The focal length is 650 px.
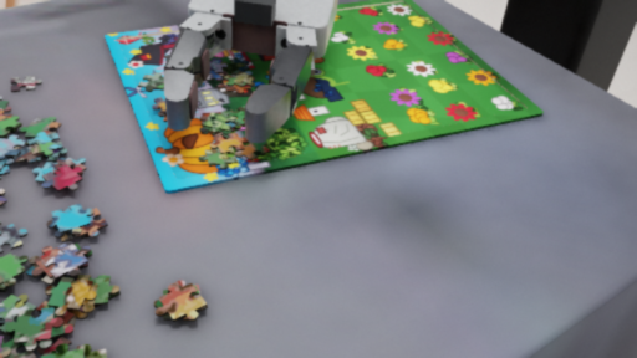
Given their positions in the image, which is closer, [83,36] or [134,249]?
[134,249]

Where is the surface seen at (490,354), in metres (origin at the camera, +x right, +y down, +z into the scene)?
(0.126, 0.128, 0.477)

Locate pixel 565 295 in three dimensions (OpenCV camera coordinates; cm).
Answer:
(19.9, 9.4, 52.7)

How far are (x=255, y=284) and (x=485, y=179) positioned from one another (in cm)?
25.8

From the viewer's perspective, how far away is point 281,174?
61.7 cm

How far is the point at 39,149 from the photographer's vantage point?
605 mm

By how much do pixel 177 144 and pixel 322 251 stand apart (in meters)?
0.192

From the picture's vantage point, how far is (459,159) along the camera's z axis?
2.152 feet

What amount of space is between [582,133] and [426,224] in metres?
0.248

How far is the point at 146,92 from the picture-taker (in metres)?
0.701

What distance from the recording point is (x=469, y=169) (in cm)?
64.5

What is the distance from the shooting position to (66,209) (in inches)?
21.78

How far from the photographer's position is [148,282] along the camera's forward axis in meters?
0.505

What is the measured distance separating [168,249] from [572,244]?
1.140ft

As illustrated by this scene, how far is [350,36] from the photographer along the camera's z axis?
32.84 inches

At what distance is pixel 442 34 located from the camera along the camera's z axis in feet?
2.806

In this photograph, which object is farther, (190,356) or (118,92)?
(118,92)

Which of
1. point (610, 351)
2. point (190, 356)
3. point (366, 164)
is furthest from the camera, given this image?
point (610, 351)

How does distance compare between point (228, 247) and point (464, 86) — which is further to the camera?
point (464, 86)

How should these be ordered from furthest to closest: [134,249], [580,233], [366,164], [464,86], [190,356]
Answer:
[464,86]
[366,164]
[580,233]
[134,249]
[190,356]

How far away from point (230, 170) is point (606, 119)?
16.82 inches

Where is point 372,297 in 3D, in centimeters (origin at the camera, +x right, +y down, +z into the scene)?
(4.2, 9.3, 51.0)

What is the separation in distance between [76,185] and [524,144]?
1.454ft
